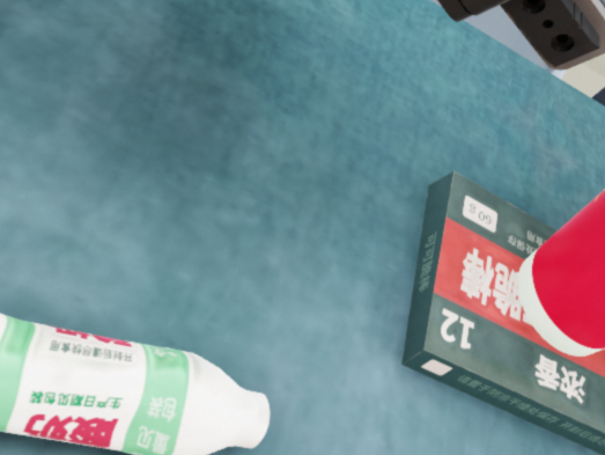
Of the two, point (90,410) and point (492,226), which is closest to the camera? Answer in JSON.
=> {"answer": "point (90,410)"}
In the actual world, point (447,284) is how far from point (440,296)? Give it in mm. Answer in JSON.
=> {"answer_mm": 9}
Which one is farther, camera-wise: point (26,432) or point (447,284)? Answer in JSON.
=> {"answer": "point (447,284)"}
